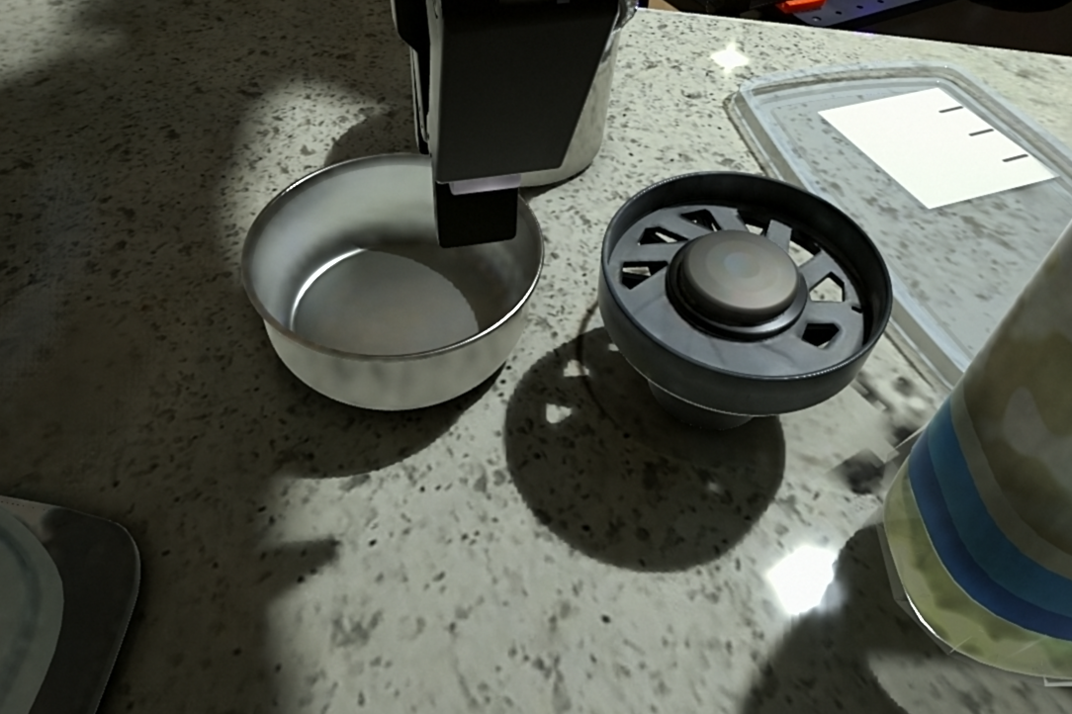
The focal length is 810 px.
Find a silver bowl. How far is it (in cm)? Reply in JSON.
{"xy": [347, 256], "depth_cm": 35.3}
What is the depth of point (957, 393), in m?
0.224
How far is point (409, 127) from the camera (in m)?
0.428
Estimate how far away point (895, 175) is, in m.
0.405
